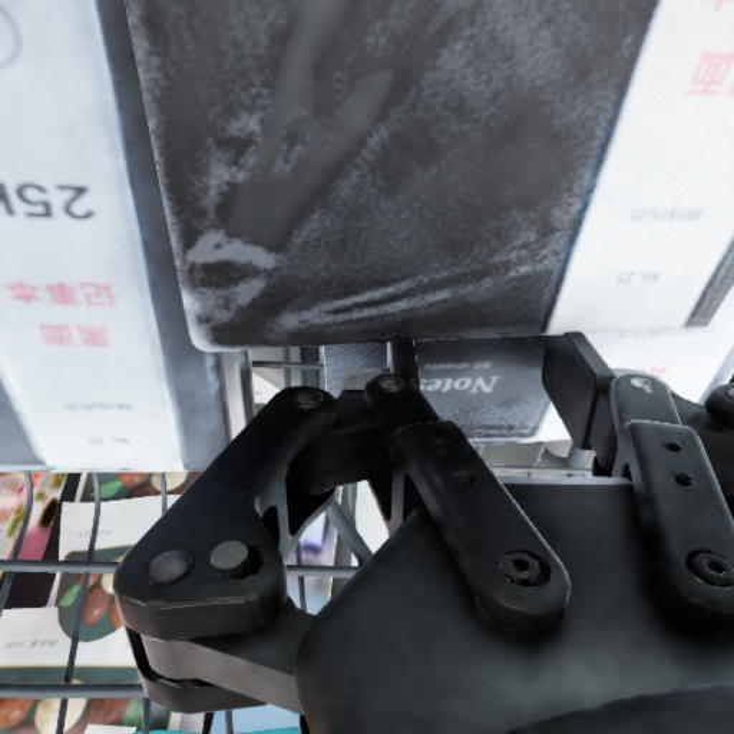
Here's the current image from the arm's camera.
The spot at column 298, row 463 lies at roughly 4.7 inches from the camera.
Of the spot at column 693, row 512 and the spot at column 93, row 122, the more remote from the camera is the spot at column 93, row 122.
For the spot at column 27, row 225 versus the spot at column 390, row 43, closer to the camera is the spot at column 390, row 43.
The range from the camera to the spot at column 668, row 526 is 3.1 inches.
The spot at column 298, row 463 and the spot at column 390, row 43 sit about 3.3 inches from each other.
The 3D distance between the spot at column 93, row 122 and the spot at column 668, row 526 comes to 5.1 inches.
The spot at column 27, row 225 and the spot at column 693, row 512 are 5.8 inches apart.
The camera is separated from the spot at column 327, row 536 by 19.1 inches.
